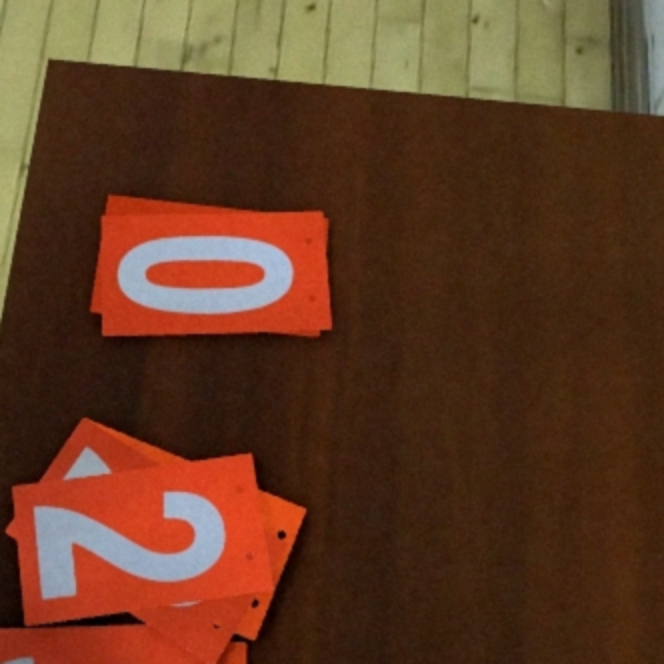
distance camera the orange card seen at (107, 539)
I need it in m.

About 0.732 m.

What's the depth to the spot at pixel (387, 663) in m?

About 0.729 m.

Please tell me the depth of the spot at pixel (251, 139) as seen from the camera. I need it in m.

About 0.840 m.

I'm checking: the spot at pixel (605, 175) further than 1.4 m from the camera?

No.

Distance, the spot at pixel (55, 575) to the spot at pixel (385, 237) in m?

About 0.289 m.

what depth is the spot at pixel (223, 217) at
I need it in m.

About 0.815 m.

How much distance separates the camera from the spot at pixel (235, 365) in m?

About 0.784 m.

